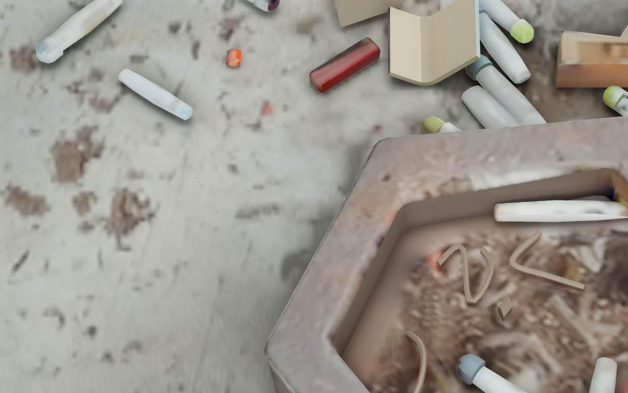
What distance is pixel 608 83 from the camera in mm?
590

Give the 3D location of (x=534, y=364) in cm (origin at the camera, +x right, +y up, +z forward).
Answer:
(4.9, -3.7, 50.8)

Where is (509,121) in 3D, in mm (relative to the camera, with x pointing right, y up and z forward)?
(49, 19, 580)

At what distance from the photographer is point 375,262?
51.3 cm

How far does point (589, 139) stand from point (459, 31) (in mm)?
73

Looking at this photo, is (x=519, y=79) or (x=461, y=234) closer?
(x=461, y=234)

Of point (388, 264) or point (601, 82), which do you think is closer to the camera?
point (388, 264)

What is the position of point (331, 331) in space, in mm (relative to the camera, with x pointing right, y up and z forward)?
(4, -29, 500)

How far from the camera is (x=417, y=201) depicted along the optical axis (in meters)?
0.521

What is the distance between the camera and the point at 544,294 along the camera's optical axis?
0.518m

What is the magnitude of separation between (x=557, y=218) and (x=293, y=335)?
0.231ft

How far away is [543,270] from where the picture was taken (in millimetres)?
522

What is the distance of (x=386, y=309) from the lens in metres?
0.515

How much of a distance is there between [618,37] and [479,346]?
11.5 cm

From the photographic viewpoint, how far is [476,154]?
527 millimetres

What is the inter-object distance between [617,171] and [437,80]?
0.257ft

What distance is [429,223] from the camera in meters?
0.528

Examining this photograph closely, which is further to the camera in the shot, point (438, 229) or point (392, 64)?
point (392, 64)

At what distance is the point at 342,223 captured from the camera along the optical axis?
51.6 centimetres

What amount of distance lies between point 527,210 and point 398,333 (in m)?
0.043
